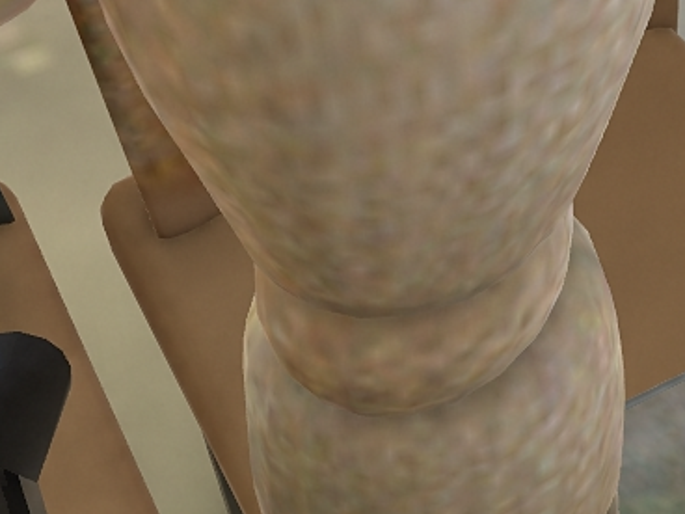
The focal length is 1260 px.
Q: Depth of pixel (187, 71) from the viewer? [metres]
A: 0.072
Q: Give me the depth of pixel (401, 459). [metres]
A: 0.105
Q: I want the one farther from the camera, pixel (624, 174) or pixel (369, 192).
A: pixel (624, 174)
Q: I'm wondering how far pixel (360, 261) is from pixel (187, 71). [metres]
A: 0.019
